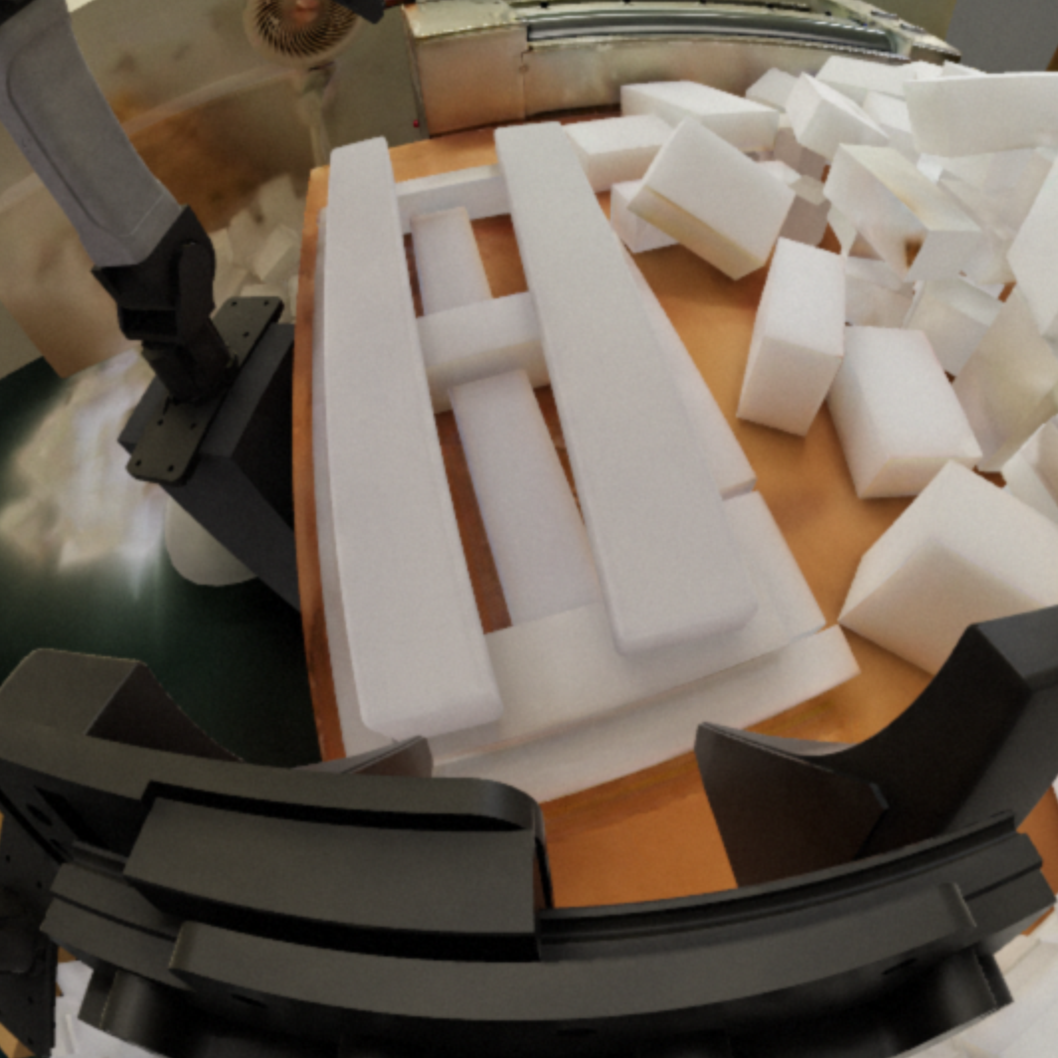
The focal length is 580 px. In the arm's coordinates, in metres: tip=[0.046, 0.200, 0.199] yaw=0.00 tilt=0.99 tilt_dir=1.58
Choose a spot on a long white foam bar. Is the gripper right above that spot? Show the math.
Long white foam bar: pixel (669, 565)
Going straight down, the gripper lands at: (570, 770)
Offset right in the picture ≈ 0.048 m
Offset up in the picture ≈ 0.081 m
Picture right, in the arm's axes = (cos(yaw), sin(yaw)) = (cos(0.00), sin(0.00)) = (1.000, 0.000)
Picture up, in the arm's axes = (-sin(yaw), cos(yaw)) = (0.000, 1.000)
Move = offset right * picture right + offset up * picture up = 0.048 * (1.000, 0.000) + 0.081 * (0.000, 1.000) = (0.048, 0.081) m
New position = tip + move = (0.046, 0.200) + (0.048, 0.081) = (0.094, 0.281) m
Length of the move = sqrt(0.048^2 + 0.081^2) = 0.094 m
Lined up (within 0.02 m)? 0.094 >= 0.02, so no
